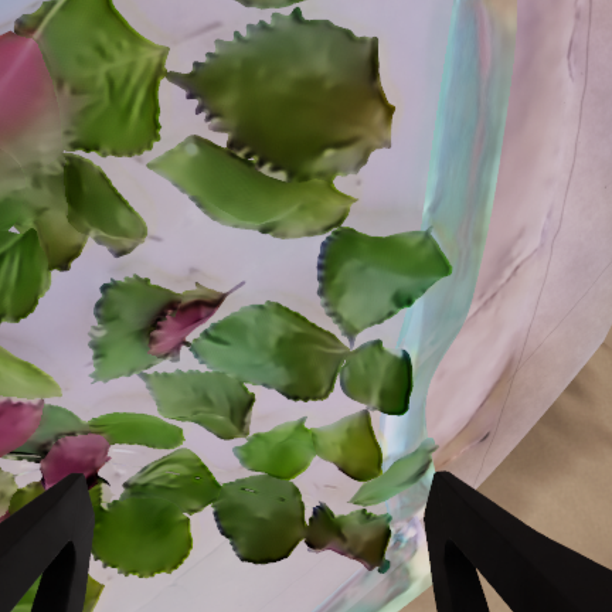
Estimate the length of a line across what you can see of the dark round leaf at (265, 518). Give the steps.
Actual size ≈ 7.2 cm
Opposite edges: (218, 529), (305, 509)
Size in pixels = √((305 - 218)² + (529 - 509)²) = 89 px
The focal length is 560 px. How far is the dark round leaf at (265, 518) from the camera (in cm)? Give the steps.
Depth = focal length · actual size / size in pixels = 560 · 7.2 / 89 = 45.3 cm
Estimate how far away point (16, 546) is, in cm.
8.0
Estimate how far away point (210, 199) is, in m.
0.20
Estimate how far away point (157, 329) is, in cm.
28.4
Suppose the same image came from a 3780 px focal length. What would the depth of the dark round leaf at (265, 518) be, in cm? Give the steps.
Depth = focal length · actual size / size in pixels = 3780 · 7.2 / 89 = 305.8 cm
